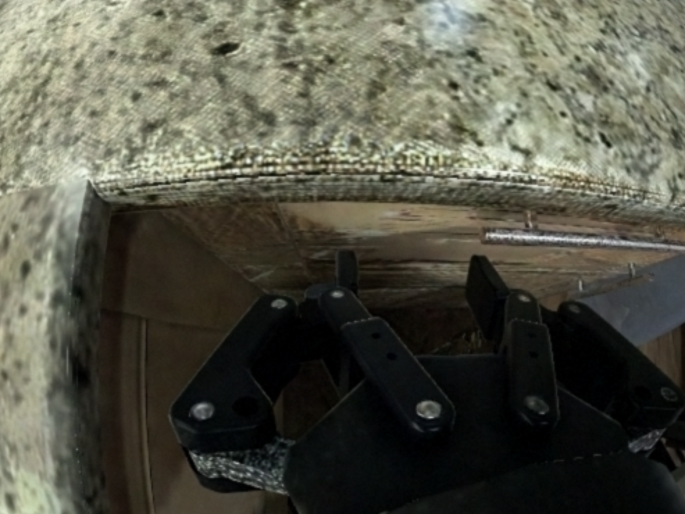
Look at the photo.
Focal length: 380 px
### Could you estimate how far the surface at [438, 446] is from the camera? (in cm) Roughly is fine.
7 centimetres

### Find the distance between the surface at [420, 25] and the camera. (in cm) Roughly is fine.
16 centimetres

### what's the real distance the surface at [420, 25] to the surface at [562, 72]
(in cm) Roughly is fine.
8 centimetres

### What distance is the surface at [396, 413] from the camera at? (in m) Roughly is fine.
0.07 metres

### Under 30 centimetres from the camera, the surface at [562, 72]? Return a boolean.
True

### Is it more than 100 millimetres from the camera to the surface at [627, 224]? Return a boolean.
True

